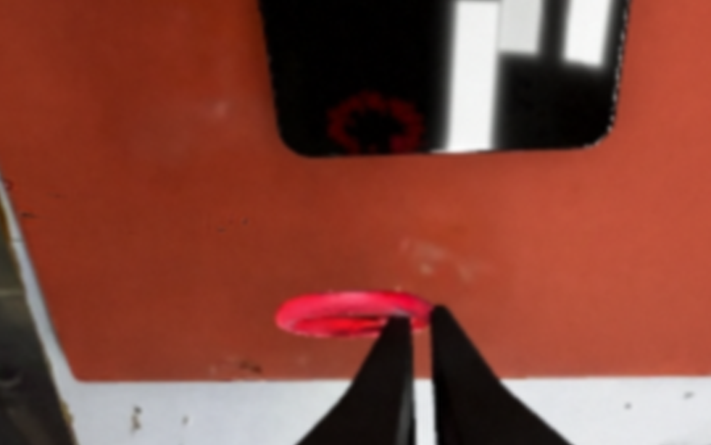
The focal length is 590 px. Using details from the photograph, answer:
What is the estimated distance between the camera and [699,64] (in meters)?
0.130

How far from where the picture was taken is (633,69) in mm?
132

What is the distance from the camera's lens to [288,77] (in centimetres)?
12.9

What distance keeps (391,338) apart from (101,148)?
0.098 m

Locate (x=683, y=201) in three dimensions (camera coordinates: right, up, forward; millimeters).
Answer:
(88, 6, 151)

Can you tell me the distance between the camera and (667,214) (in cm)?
15.4

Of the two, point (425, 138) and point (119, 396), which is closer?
point (425, 138)

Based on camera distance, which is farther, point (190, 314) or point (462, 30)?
point (190, 314)

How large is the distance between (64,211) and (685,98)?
162 mm

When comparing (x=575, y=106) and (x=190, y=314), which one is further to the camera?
(x=190, y=314)

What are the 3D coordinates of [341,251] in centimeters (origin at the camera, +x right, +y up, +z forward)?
(-0.3, -0.7, 16.8)

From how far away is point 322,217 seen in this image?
16.2 centimetres

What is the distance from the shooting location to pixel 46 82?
146 millimetres

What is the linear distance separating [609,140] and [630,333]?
0.068 m

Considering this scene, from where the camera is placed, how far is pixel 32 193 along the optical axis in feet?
0.539

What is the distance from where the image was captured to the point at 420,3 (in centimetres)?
11.7

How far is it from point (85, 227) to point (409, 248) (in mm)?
87
